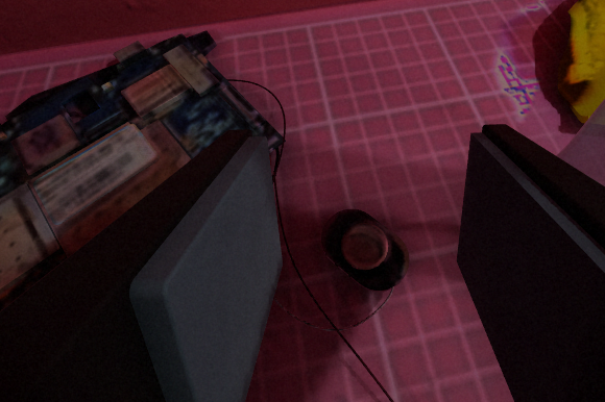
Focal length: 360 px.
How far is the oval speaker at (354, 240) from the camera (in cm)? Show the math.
Physical size ≈ 2.5 cm
Endpoints: (328, 219), (402, 280)
Apparent size = sqrt((402 - 328)^2 + (280 - 219)^2) = 96 px
Depth = focal length * physical size / apparent size = 360 * 2.5 / 96 = 9.4 cm
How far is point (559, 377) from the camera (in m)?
0.037
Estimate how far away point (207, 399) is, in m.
0.037
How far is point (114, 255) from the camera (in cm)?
3.1
